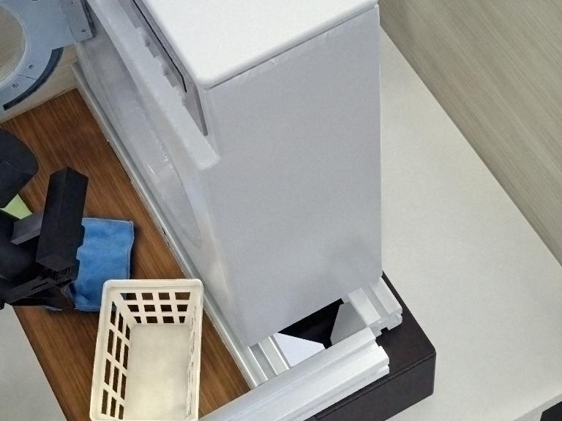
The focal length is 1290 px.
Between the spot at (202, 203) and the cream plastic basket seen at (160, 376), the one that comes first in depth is the spot at (202, 203).
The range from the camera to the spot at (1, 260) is 3.9 ft.
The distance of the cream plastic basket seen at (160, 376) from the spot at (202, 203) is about 1.0 ft.
